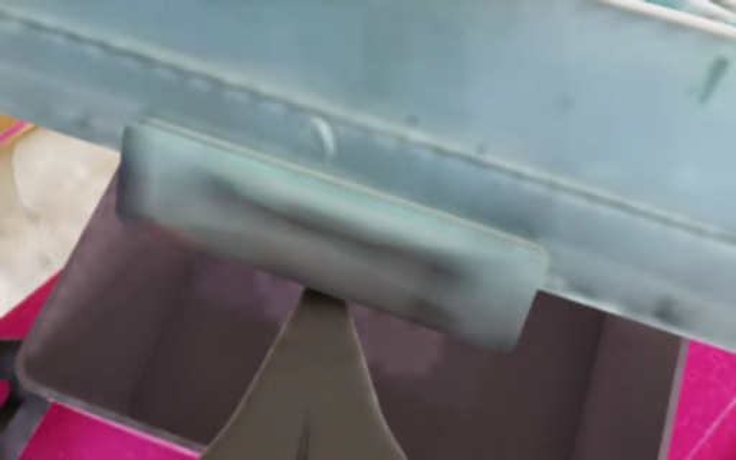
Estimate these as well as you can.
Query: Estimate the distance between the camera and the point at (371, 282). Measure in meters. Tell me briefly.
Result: I'd estimate 0.100 metres.
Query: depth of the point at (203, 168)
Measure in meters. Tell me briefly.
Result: Close to 0.100 metres.
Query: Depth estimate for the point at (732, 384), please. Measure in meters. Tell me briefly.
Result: I'd say 0.251 metres.
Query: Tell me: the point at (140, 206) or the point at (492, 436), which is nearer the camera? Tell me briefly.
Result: The point at (140, 206).
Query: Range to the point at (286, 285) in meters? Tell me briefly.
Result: That's 0.259 metres.
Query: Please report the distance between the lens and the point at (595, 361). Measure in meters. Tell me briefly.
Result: That's 0.249 metres.
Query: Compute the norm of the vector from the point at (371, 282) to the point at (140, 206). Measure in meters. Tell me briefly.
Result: Close to 0.032 metres.
